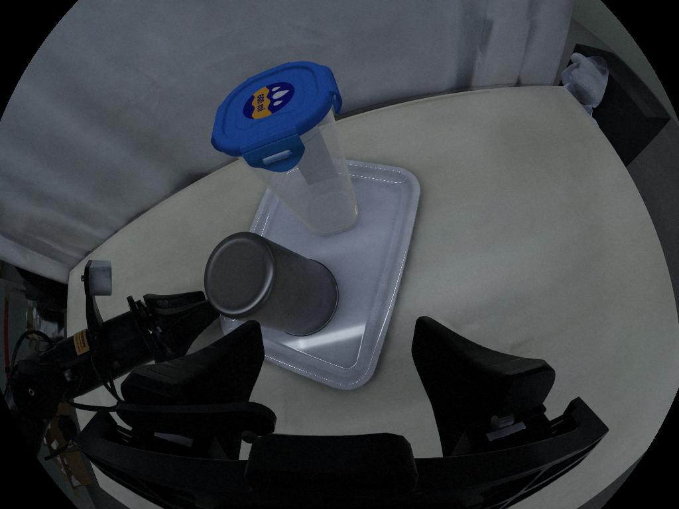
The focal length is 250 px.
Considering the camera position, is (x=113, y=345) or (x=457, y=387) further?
(x=113, y=345)

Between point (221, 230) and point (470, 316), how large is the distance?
33.5 centimetres

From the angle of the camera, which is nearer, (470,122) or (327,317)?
(327,317)

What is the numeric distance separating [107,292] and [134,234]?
1.084ft

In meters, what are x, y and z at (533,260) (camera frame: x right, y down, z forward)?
(0.222, 0.006, 0.228)

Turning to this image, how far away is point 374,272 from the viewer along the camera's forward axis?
0.867 ft

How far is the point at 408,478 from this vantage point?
21 mm

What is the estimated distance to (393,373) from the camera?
233mm

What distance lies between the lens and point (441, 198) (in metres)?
0.273

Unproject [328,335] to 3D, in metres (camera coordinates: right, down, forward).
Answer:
(-0.012, 0.086, 0.256)

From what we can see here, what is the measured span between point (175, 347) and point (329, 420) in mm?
176

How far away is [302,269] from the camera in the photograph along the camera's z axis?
0.195 metres

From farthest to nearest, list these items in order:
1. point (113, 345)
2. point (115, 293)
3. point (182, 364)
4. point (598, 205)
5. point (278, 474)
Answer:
point (115, 293)
point (598, 205)
point (113, 345)
point (182, 364)
point (278, 474)

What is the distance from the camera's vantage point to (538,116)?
274 mm

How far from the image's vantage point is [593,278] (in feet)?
0.652

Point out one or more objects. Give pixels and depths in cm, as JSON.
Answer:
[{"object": "metal cup", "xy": [298, 298], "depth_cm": 18.4}, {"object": "blue lid", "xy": [270, 95], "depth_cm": 13.5}]

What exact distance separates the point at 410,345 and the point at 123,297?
50.0 cm

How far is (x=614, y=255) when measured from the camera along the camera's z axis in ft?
0.637
